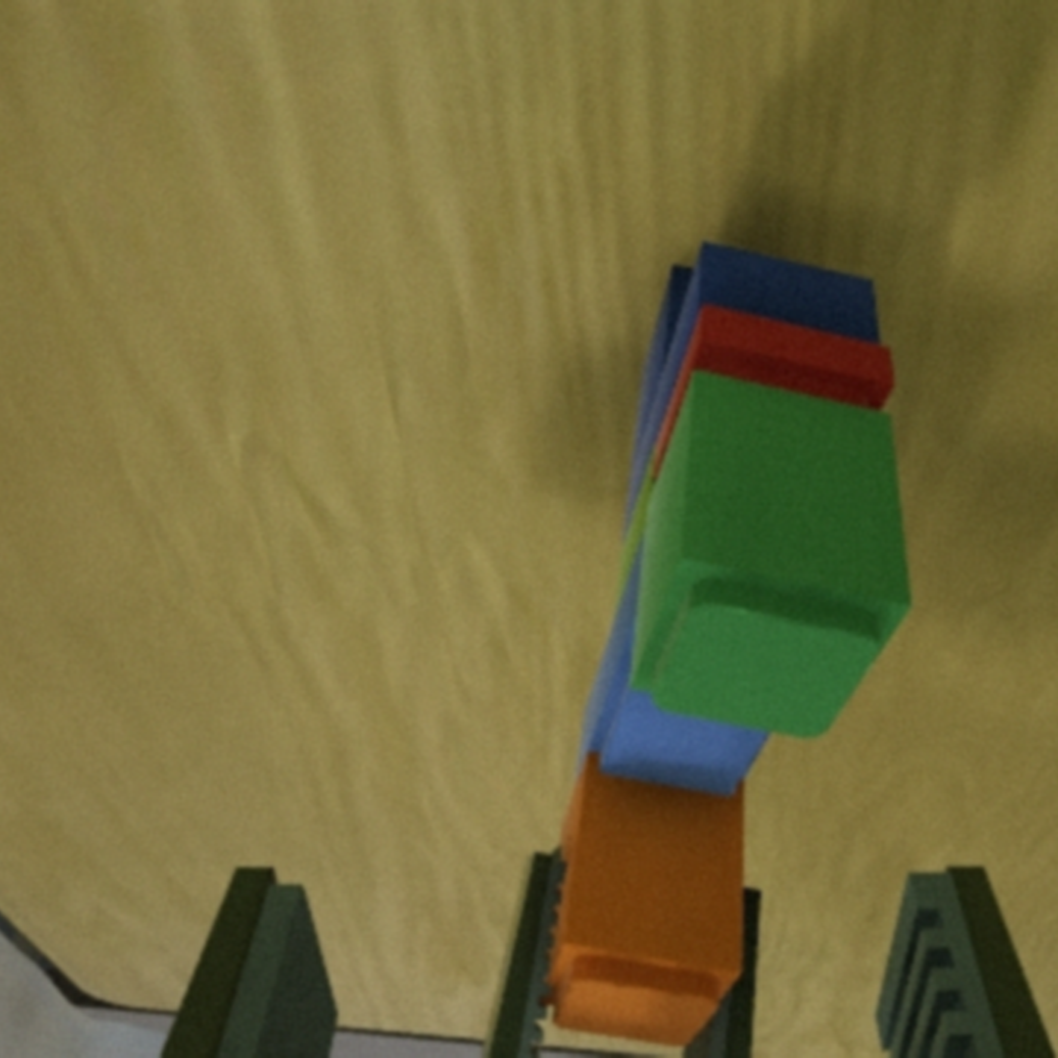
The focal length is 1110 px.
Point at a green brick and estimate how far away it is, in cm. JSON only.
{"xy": [780, 621], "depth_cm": 14.6}
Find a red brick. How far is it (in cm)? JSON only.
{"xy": [756, 348], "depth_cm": 17.4}
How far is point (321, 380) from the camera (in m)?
0.283
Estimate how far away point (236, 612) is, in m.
0.361
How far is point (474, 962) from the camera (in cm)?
56.9
